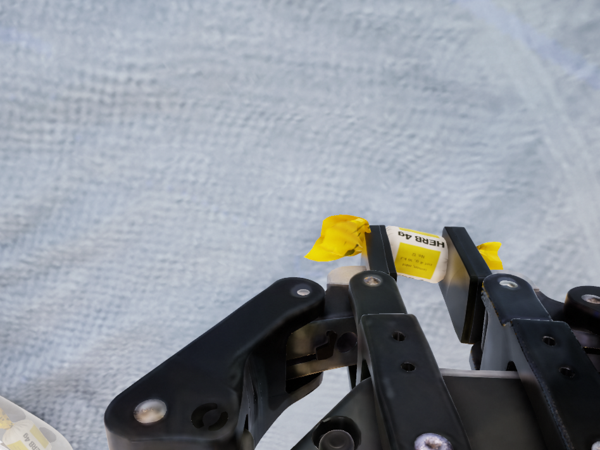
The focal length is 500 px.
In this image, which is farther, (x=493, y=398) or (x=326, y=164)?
(x=326, y=164)

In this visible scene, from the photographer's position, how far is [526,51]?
0.644ft

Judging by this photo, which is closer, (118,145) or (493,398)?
(493,398)

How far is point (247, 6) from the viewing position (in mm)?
195

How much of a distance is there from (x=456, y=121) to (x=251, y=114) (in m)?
0.086

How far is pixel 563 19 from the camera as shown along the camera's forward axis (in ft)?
0.629

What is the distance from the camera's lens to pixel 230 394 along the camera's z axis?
8.9 cm

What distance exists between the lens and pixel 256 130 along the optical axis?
0.697ft

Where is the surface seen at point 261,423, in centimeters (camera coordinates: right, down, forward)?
(-0.8, 4.4, 11.0)

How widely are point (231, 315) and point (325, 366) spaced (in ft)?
0.097

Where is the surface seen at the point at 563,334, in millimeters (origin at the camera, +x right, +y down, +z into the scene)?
(52, 22, 97)

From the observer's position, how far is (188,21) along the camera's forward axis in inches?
7.71

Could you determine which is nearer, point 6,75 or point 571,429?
point 571,429

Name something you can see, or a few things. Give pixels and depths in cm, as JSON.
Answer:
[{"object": "wrapped candy", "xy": [431, 259], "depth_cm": 15.9}]

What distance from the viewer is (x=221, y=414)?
85mm

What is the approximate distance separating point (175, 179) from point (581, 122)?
0.175 meters

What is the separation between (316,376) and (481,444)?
0.170 ft

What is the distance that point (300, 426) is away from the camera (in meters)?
0.271
